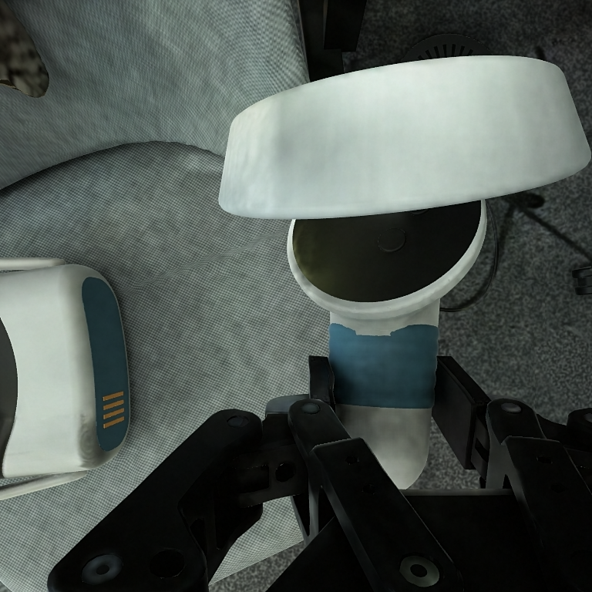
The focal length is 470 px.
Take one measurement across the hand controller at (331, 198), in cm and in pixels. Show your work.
Real span ≈ 7.6 cm
Edge pixels: (227, 142), (467, 271)
Span in pixels = √((467 − 227)² + (271 − 142)²) = 272 px
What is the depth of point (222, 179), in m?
0.12
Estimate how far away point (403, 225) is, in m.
0.15
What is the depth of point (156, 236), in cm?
45.0
